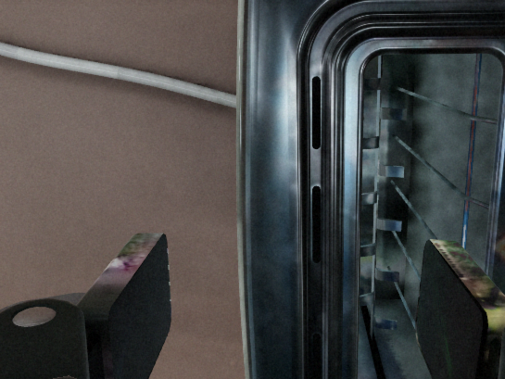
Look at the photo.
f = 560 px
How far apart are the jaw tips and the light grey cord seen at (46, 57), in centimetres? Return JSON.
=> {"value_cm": 25.4}
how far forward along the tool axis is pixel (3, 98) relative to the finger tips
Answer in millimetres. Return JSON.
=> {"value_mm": 218}
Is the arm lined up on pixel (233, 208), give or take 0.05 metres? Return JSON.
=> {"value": false}
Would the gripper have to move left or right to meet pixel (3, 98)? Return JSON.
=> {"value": "left"}
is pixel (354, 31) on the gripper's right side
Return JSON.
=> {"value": true}
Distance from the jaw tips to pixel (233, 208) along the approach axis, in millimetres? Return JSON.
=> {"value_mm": 217}
